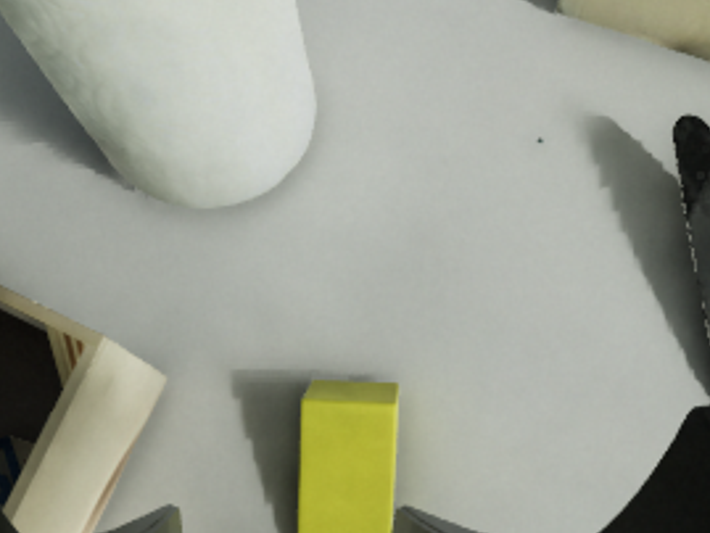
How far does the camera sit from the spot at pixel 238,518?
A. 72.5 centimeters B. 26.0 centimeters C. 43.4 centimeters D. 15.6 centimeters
B
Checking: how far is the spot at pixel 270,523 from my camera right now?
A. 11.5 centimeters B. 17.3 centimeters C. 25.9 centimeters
C
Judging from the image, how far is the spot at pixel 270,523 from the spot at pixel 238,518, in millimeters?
11 millimeters
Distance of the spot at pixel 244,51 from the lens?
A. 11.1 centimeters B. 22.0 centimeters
B
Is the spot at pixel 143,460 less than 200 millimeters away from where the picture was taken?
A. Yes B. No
B
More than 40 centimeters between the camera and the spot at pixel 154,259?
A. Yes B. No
B
